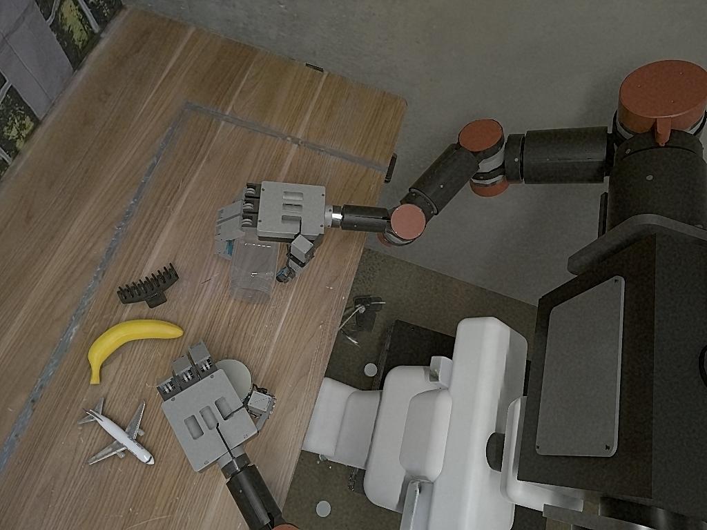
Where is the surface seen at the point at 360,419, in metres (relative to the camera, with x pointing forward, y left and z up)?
(1.218, -0.019, -0.401)

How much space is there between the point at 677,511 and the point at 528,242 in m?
1.16

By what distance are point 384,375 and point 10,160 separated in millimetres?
1074

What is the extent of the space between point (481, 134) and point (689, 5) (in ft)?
1.28

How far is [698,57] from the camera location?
870mm

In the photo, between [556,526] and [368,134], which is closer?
[368,134]

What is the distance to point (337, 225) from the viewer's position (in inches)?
32.68

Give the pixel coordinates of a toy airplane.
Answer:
[127, 437]

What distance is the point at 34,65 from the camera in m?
0.95

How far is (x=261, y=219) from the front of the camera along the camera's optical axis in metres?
0.80

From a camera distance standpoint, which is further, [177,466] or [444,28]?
[444,28]

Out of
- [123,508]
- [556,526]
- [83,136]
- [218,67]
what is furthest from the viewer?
[556,526]

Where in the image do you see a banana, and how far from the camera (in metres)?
(101,352), 0.831 metres

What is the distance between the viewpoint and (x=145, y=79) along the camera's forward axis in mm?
1079

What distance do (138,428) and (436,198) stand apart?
26.44 inches

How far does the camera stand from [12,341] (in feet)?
2.75

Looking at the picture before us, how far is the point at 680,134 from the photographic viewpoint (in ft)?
2.33

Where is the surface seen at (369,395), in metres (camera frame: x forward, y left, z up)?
(1.239, -0.041, -0.344)

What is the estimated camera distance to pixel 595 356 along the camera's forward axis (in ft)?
1.99
